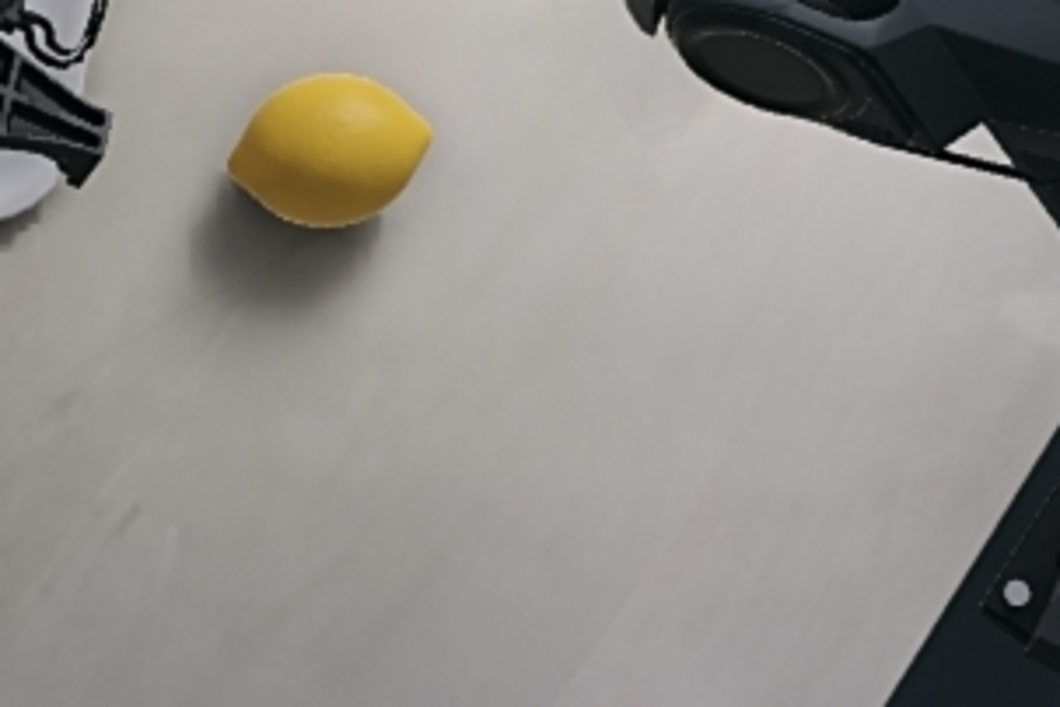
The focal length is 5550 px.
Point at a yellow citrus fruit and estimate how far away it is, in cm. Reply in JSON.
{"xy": [348, 120], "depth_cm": 189.1}
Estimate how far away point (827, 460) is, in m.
1.93
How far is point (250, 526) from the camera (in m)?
1.88
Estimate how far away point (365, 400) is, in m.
1.91
